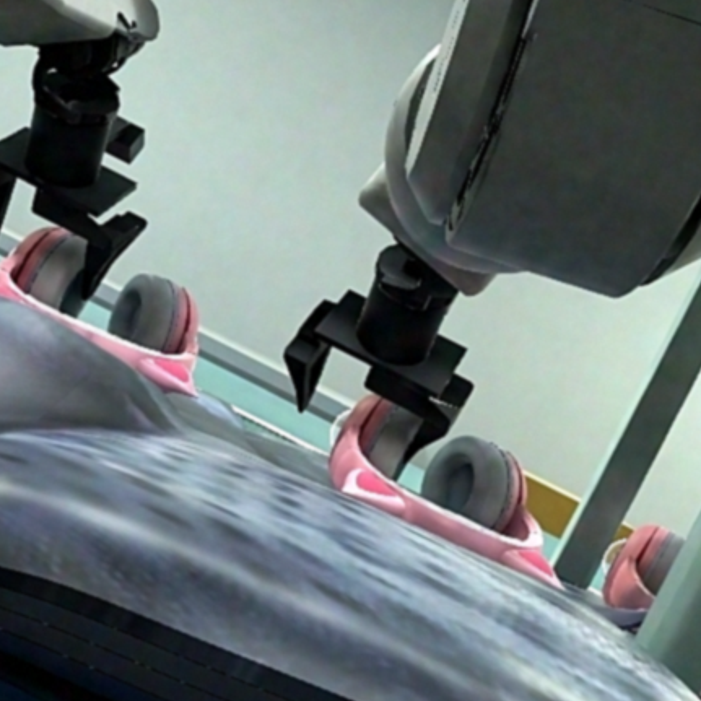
1. Distance of pixel (x=15, y=475) from the lens? Roughly is fine.
Somewhere near 32 centimeters.
2. Distance, pixel (x=547, y=174) to pixel (x=7, y=457)? Roughly is fine.
It comes to 17 centimeters.
3. I want the depth gap: how far behind pixel (x=280, y=646) is pixel (x=129, y=126)? Roughly is fine.
My estimate is 68 centimeters.
4. pixel (x=635, y=557) or pixel (x=400, y=230) nearer to camera
It looks like pixel (x=400, y=230) is nearer.
5. How far does pixel (x=547, y=174) lie from the point of view of this shot? Roughly is fine.
Roughly 30 centimeters.
6. Distance, pixel (x=635, y=557) to pixel (x=280, y=646)? Roughly is fine.
About 72 centimeters apart.
